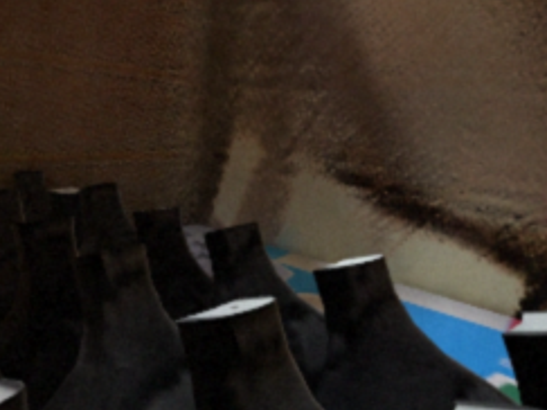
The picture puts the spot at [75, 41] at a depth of twenty-four centimetres.
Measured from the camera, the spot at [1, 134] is twenty-one centimetres away.
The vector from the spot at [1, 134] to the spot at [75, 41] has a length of seven centimetres.
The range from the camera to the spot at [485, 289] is twenty-four centimetres.
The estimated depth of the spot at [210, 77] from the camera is thirty-three centimetres.
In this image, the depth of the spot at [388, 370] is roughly ten centimetres.
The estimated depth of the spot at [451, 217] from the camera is twenty-five centimetres.
